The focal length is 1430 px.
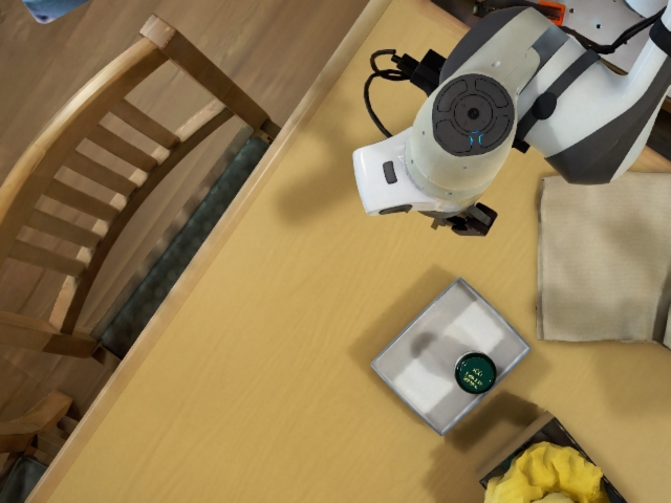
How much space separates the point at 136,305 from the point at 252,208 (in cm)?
41.0

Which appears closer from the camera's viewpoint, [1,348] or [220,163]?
[220,163]

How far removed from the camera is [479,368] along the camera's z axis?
1697 mm

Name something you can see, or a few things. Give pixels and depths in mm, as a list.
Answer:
- black box (495, 465): 1704 mm
- chair (79, 121): 1762 mm
- blue-grey open box (441, 329): 1809 mm

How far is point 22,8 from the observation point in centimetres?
265.6

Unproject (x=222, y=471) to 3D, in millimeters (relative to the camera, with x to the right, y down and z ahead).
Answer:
(-143, 280, 1823)

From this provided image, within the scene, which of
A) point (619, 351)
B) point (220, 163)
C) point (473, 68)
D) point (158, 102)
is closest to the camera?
point (473, 68)

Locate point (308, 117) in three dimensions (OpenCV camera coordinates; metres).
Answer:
(-0.034, -0.171, 1.834)

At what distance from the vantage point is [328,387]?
1.818 metres

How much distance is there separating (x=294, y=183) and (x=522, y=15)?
63.1cm

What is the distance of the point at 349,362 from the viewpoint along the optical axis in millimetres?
1818

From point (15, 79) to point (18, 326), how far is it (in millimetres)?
873

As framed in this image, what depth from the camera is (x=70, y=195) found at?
74.33 inches

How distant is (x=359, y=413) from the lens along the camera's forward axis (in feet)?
5.952

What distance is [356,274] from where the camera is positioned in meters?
1.822

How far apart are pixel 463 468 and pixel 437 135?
71.1 cm

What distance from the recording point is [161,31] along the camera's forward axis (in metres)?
1.753

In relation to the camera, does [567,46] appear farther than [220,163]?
No
